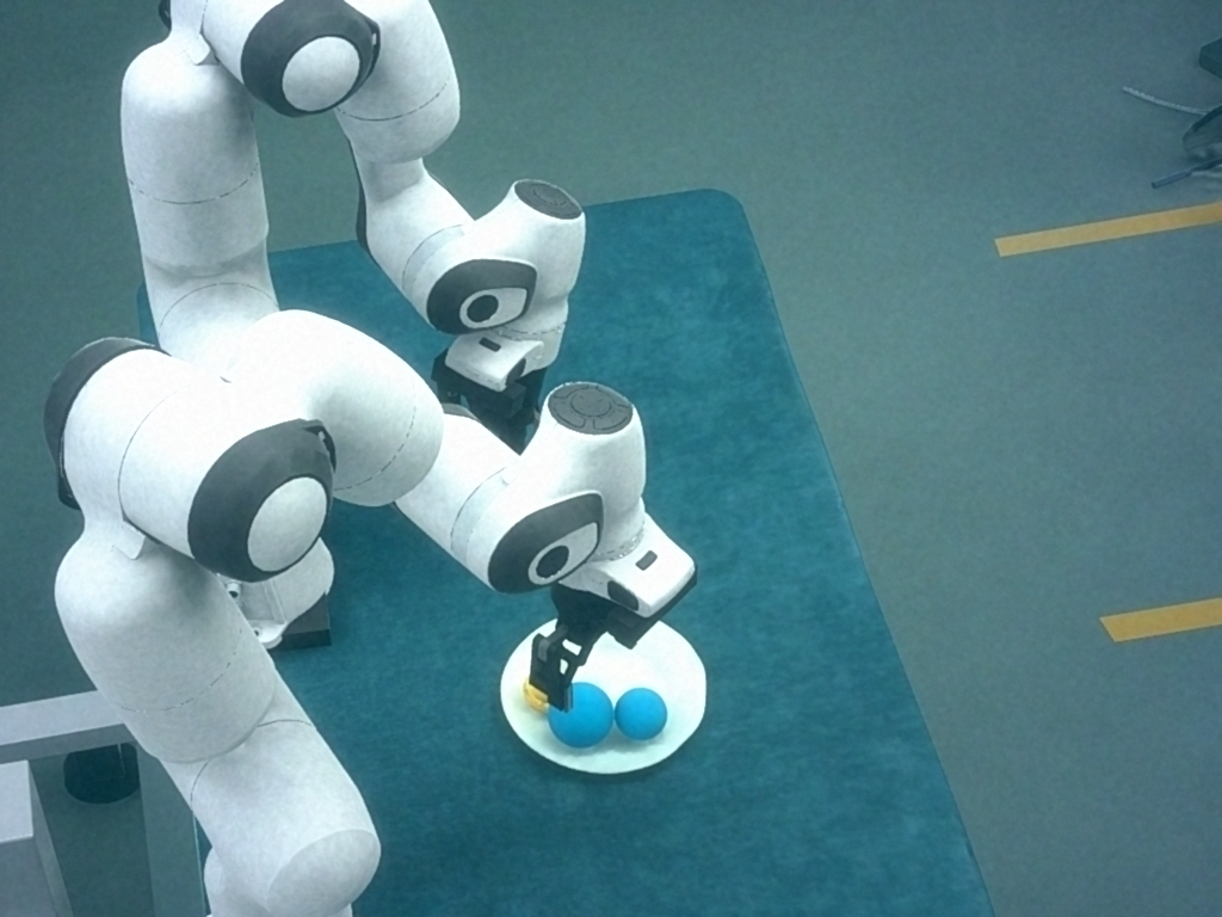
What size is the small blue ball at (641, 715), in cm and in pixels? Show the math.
Real size ~ 4.9 cm
Edge pixels: (641, 686), (641, 739)
Apparent size = 739 - 686 = 53 px
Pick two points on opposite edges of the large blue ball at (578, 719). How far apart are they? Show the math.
Real size ~ 6.2 cm
Edge pixels: (558, 740), (606, 692)
Apparent size = sqrt((606 - 558)**2 + (740 - 692)**2) = 68 px
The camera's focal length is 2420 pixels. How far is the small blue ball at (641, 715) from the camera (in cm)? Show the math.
Distance = focal length * real size / apparent size = 2420 * 4.9 / 53 = 223.7 cm
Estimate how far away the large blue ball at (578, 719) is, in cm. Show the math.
Distance = focal length * real size / apparent size = 2420 * 6.2 / 68 = 220.6 cm
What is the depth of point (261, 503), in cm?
152.3
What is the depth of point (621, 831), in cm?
221.7
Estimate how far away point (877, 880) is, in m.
2.179
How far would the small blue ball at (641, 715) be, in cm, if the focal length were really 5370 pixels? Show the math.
Distance = focal length * real size / apparent size = 5370 * 4.9 / 53 = 496.5 cm
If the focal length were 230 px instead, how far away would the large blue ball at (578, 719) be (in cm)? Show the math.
Distance = focal length * real size / apparent size = 230 * 6.2 / 68 = 21.0 cm
